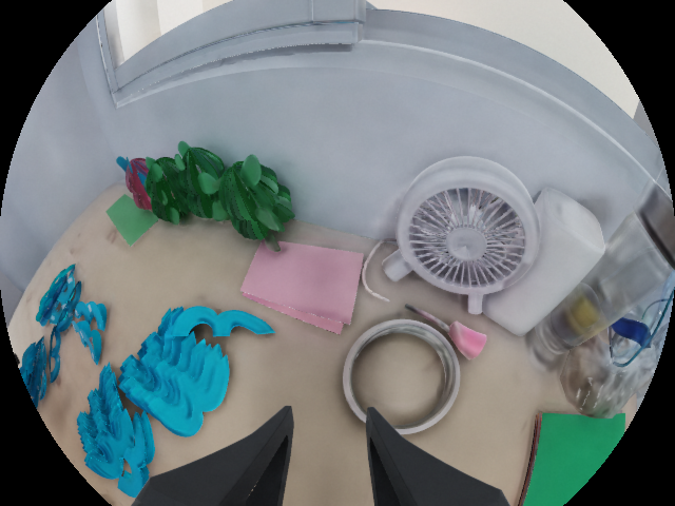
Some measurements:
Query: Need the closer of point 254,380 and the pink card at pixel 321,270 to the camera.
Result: Point 254,380
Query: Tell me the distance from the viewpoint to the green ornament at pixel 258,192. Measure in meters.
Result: Approx. 0.212 meters
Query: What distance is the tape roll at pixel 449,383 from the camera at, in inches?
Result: Approx. 5.9 inches
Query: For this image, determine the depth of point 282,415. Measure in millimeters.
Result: Approx. 77 millimeters
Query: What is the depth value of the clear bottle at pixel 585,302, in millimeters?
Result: Approx. 115 millimeters
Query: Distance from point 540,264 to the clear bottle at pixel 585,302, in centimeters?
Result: Approx. 6.2 centimeters
